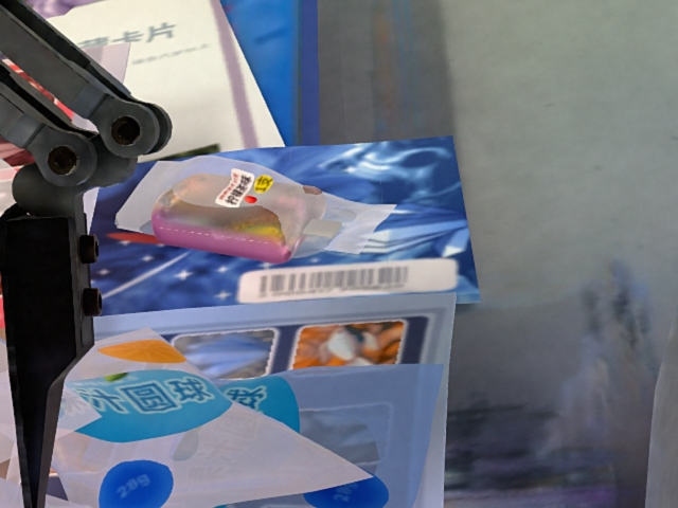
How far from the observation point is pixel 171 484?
0.54 m

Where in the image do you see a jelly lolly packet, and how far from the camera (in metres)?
(267, 230), 0.706 metres

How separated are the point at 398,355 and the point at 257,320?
0.176 feet

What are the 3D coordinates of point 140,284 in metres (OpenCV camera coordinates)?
(-0.068, 0.010, 0.708)

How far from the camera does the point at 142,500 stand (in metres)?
0.54

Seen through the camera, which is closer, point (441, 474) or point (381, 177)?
point (441, 474)

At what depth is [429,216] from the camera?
72.5 cm

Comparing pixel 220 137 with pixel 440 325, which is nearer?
pixel 440 325

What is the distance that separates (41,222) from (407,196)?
14.42 inches

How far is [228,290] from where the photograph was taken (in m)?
0.70

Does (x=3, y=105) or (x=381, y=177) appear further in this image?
(x=381, y=177)

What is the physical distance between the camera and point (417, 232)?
71.7cm

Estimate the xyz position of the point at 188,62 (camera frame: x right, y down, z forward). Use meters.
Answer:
(-0.064, -0.081, 0.876)

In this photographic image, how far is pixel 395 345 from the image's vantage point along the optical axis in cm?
64.1

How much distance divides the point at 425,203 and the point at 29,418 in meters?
0.36

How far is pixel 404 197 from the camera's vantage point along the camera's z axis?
2.418 feet

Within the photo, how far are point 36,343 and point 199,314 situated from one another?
0.953 feet

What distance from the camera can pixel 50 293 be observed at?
381 mm
